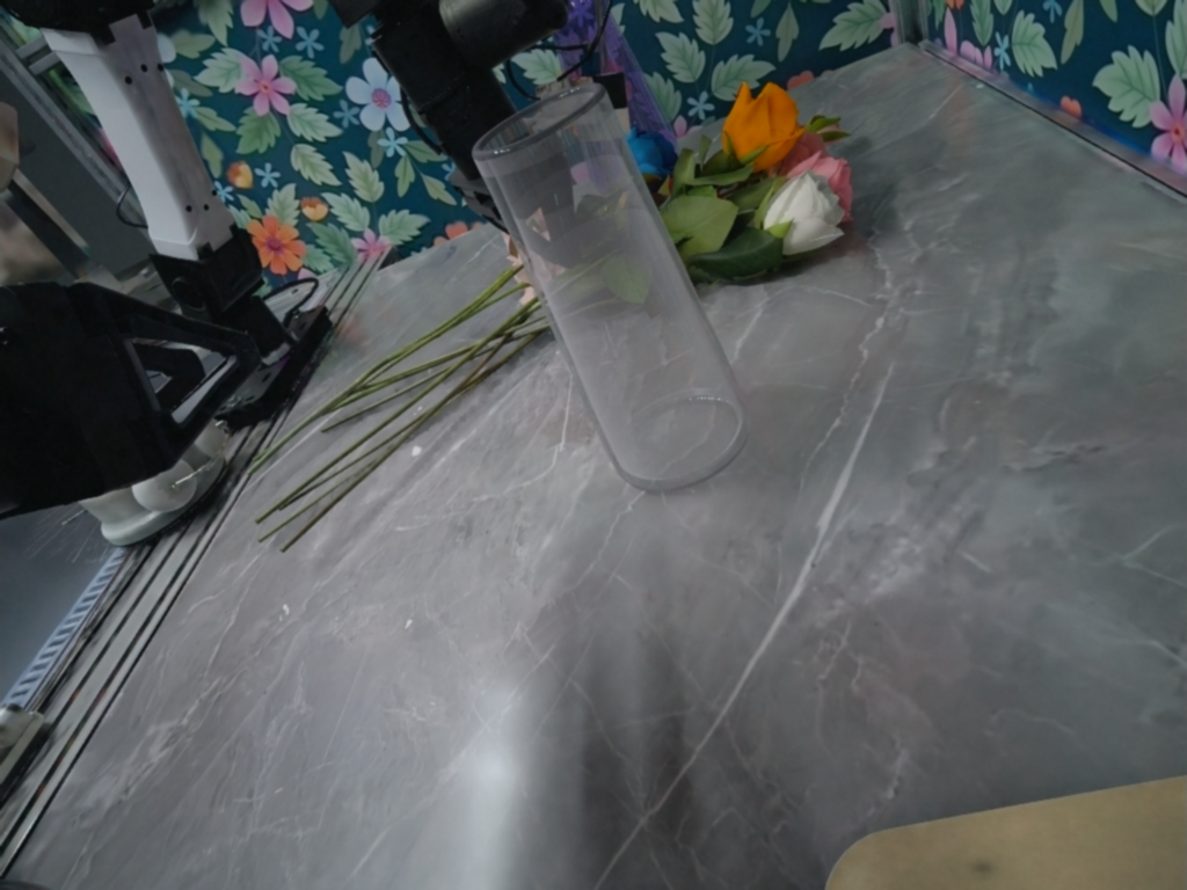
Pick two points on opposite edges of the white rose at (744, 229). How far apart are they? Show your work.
True size ≈ 11.6 cm
Edges: (679, 246), (839, 205)
Apparent size = √((839 - 679)² + (246 - 205)²) = 165 px
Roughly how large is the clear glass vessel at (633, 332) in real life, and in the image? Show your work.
True size ≈ 20.6 cm
Edges: (531, 105), (701, 483)
Apparent size = √((701 - 531)² + (483 - 105)²) = 414 px
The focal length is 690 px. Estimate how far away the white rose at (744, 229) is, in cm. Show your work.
Depth = focal length · true size / apparent size = 690 · 11.6 / 165 = 48.5 cm
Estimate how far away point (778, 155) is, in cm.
53.6
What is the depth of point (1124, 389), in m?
0.315
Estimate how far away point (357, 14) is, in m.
0.431
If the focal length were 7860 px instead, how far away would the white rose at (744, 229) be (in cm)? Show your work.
Depth = focal length · true size / apparent size = 7860 · 11.6 / 165 = 552.6 cm
